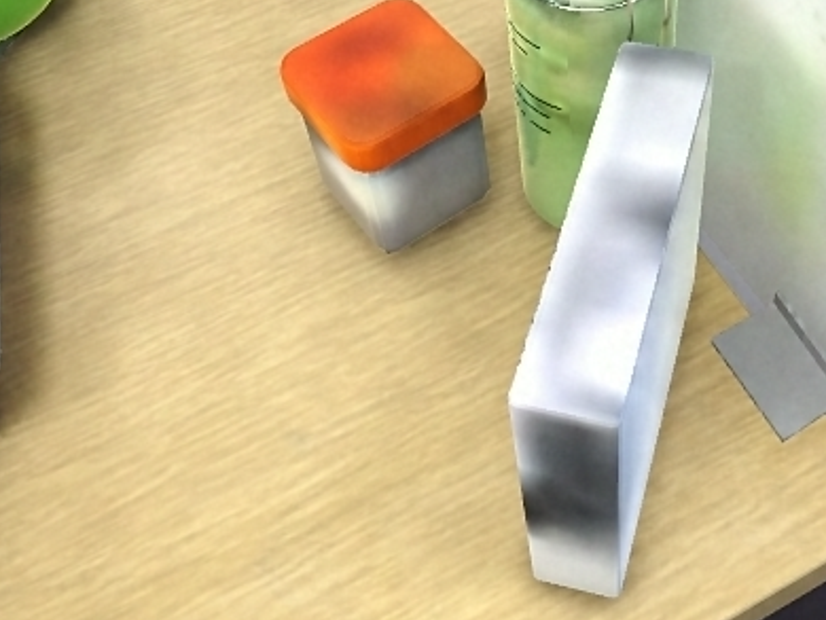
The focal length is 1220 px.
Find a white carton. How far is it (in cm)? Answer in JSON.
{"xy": [581, 352], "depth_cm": 36.9}
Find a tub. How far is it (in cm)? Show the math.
Pixel: (409, 73)
Edges: (347, 21), (452, 217)
Apparent span = √((452 - 347)² + (217 - 21)²) = 222 px
Actual span ≈ 10.2 cm
Depth = focal length × actual span / apparent span = 1220 × 10.2 / 222 = 56.1 cm
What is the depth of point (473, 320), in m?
0.551
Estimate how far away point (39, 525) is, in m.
0.503
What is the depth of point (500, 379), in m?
0.532
